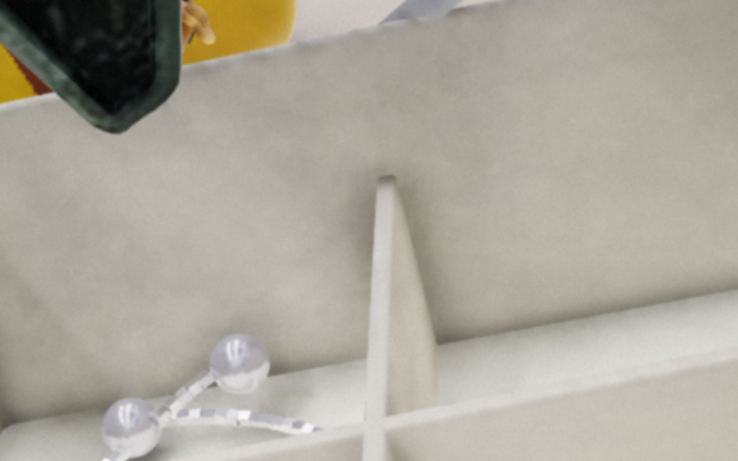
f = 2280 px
How do the spot at (58, 31) and the spot at (700, 34) compare, which is closer to the camera?

the spot at (58, 31)

Looking at this photo, is the spot at (350, 27) farther from the camera than the silver bangle near (237, 363)? Return a boolean.

true

The silver bangle near (237, 363) to the spot at (228, 276), how far (millimetres)?

20 mm

I'm wondering how far the spot at (58, 31) is from the spot at (532, 111). Use millimetres.

101 mm

Can you tell how far the spot at (7, 443) is from the camera (millimetres)?

398 mm

How far does the camera sit from the spot at (524, 195) (millimetres)?

380 mm

How far is the spot at (532, 111) from me, looking through this camera (millimetres)?

373 mm

Can you tell how far the spot at (228, 276) is from the camera (millimetres)?

389 mm

